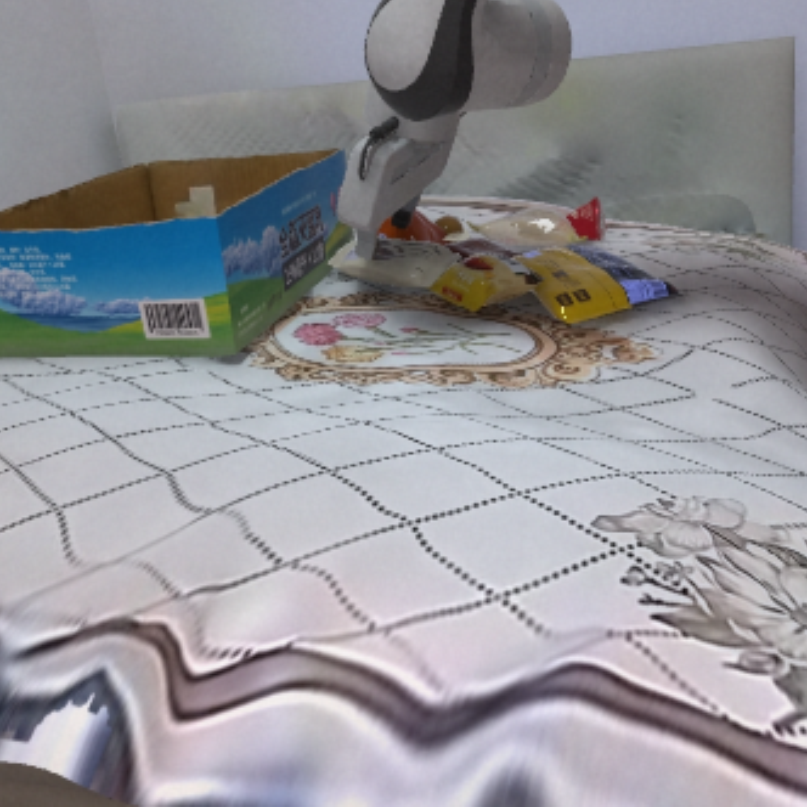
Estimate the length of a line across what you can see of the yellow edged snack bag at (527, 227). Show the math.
Actual span ≈ 11.0 cm
Edge pixels: (469, 227), (573, 227)
Span in the image = 573 - 469 = 104 px
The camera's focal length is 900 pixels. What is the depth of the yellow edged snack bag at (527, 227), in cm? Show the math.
Distance = focal length × actual span / span in the image = 900 × 11.0 / 104 = 95.2 cm
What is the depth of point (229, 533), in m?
0.474
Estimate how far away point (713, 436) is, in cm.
58.2
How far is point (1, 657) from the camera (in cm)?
46.0
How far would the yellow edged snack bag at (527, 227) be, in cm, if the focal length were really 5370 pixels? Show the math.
Distance = focal length × actual span / span in the image = 5370 × 11.0 / 104 = 568.0 cm
